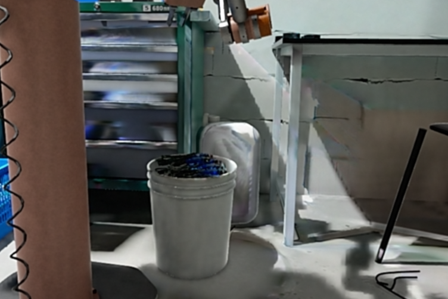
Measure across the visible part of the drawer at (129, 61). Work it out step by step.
Actual span ~ 10.5 cm
Edges: (129, 45), (129, 73)
Span in pixels = 73 - 45 = 28 px
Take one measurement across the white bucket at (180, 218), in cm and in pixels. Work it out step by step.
Actual span ~ 25.2 cm
Edges: (152, 218), (231, 216)
Span in pixels = sqrt((231 - 152)**2 + (218 - 216)**2) = 79 px
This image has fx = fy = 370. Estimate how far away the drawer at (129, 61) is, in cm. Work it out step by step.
Depth = focal length * actual span / span in pixels = 370 * 10.5 / 28 = 138.8 cm
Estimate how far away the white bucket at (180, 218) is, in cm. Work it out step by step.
Depth = focal length * actual span / span in pixels = 370 * 25.2 / 79 = 118.0 cm
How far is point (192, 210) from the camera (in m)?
1.101
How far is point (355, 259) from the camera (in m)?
1.286
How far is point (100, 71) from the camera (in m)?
1.416
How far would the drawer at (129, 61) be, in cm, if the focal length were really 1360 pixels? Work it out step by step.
Depth = focal length * actual span / span in pixels = 1360 * 10.5 / 28 = 510.0 cm
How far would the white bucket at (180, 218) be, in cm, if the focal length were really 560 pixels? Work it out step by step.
Depth = focal length * actual span / span in pixels = 560 * 25.2 / 79 = 178.6 cm
